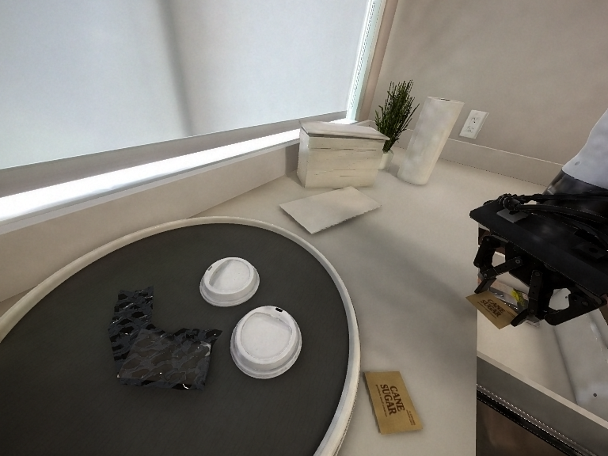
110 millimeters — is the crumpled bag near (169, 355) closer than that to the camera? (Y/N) N.
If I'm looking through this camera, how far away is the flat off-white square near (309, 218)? 561 millimeters.
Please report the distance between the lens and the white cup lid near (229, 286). 336 millimeters.
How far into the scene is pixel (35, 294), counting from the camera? 299 millimeters.
